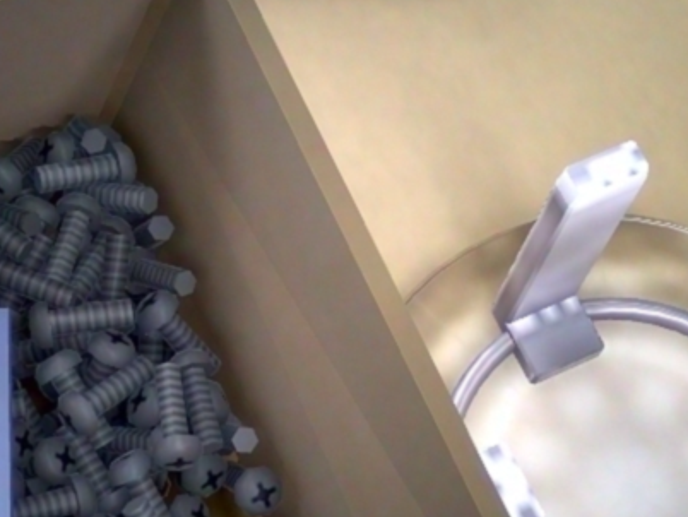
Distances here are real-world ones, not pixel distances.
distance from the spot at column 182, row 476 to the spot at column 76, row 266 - 4.4 centimetres
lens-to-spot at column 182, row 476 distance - 34.2 centimetres
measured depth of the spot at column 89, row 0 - 30.3 centimetres
